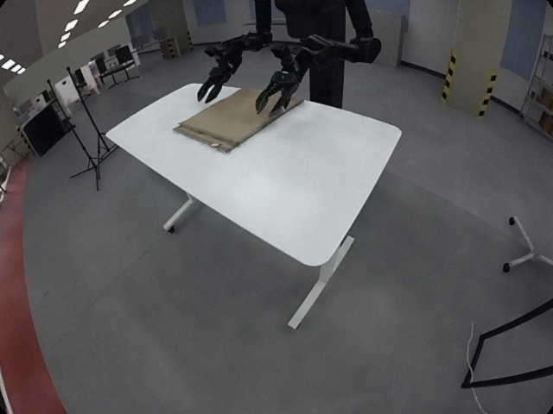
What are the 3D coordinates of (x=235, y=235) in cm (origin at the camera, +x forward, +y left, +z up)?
(144.0, 25.6, -17.5)

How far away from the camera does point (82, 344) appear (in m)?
0.952

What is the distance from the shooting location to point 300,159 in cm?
61.1

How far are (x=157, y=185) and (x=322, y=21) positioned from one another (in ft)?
5.630

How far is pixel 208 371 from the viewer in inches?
36.15

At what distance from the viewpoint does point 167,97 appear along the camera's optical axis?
1.109 m

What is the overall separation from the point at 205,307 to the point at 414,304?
1128 mm

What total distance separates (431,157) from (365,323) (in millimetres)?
1609

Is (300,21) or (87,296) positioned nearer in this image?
(300,21)

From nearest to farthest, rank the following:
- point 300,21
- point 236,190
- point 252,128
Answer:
point 236,190
point 252,128
point 300,21

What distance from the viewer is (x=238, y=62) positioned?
0.882 m

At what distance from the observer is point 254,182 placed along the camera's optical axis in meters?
0.568

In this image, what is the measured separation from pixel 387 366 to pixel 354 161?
98.0cm

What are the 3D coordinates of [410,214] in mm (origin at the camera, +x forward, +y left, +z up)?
(1415, -912, -50)

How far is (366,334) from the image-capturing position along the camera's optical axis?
980mm

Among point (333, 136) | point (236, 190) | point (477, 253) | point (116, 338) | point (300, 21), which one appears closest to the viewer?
point (236, 190)

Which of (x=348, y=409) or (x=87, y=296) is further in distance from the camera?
(x=87, y=296)

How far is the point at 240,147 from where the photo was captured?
0.673m

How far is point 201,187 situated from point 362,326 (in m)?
0.992

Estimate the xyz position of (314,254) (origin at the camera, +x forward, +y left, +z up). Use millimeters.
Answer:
(425, -70, -89)

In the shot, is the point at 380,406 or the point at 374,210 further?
the point at 374,210

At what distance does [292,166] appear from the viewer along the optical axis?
59.5 cm

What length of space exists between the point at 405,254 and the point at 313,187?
3.372ft
